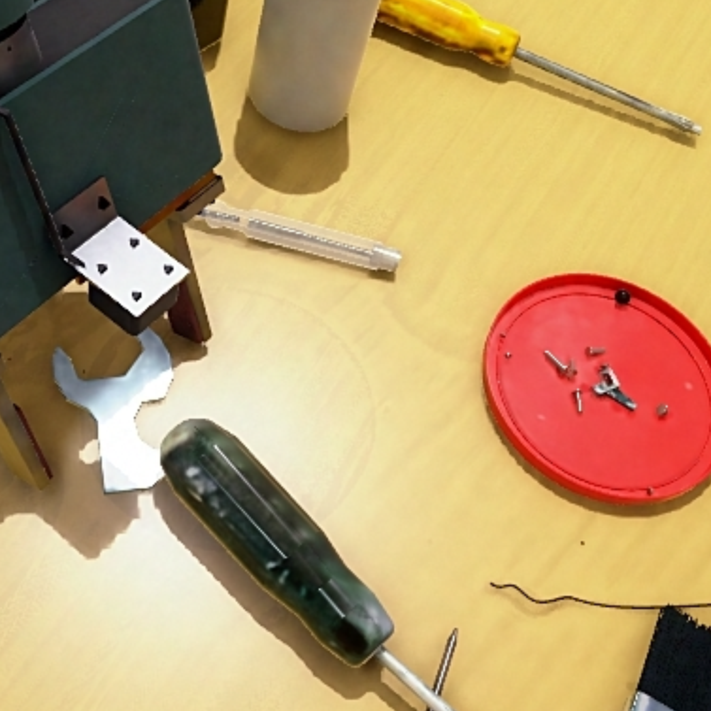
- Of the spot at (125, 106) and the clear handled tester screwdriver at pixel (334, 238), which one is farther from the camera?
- the clear handled tester screwdriver at pixel (334, 238)
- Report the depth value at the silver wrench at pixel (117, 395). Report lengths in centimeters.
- 48.4 centimetres
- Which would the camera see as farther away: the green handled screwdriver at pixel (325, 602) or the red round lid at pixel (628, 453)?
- the red round lid
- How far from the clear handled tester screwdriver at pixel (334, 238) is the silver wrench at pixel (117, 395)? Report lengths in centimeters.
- 12.8 centimetres
